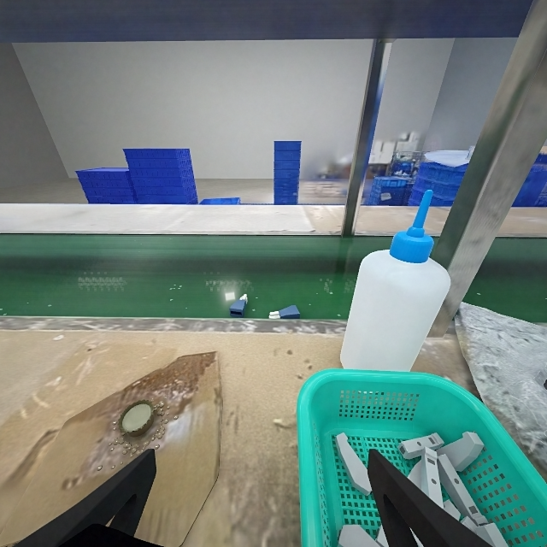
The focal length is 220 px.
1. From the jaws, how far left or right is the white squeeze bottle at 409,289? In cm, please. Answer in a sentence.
Relative to the jaws, the side-to-side position of the white squeeze bottle at 409,289 is 11.4 cm right.
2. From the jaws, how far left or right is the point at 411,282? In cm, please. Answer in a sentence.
Relative to the jaws, the side-to-side position of the point at 411,282 is 11.5 cm right.
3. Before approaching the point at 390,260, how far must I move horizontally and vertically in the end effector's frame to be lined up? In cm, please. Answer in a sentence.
Aligning the claw with the point at 390,260 in the gripper's frame takes 10.6 cm right and 8.4 cm up.
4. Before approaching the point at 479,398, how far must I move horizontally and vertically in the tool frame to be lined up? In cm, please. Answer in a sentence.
To line the gripper up with the point at 479,398 in its own frame, it should move 23.4 cm right and 7.3 cm down.
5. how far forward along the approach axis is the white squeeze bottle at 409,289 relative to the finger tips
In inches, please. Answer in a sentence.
In the gripper's forward direction, the gap from the tips to the white squeeze bottle at 409,289 measures 3.3 in.
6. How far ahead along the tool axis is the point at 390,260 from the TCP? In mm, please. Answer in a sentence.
The gripper's remaining advance to be level with the point at 390,260 is 101 mm.
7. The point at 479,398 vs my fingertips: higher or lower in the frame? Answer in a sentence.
The point at 479,398 is higher in the frame.
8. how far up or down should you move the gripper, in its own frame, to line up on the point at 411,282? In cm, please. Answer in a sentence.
In the tool frame, the vertical correction needed to align with the point at 411,282 is 6.8 cm up.
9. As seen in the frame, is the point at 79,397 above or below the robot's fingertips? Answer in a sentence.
In the frame, the point at 79,397 is above the robot's fingertips.
